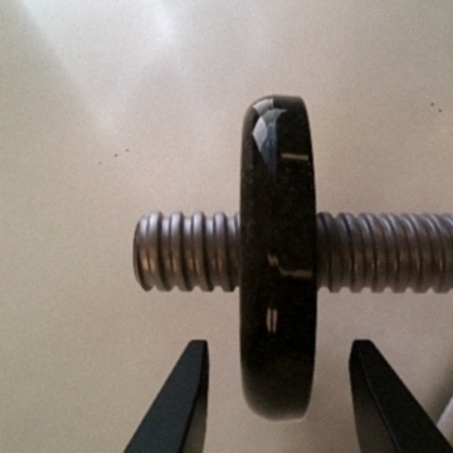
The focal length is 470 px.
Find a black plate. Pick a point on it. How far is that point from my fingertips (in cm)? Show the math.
Where the fingertips would meet: pixel (279, 352), depth ≈ 11.5 cm
Black plate: pixel (285, 337), depth ≈ 9.9 cm
Forward = object depth - fingertip depth = 9.9 - 11.5 = -1.6 cm
Right of the fingertips ≈ 0.0 cm
Down from the fingertips ≈ -0.8 cm
Total distance = √(forward² + right² + down²) = √((-1.6)² + 0.0² + (-0.8)²) = 1.8 cm
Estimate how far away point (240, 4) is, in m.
0.322
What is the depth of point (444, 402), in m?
0.175
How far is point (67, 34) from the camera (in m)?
0.340
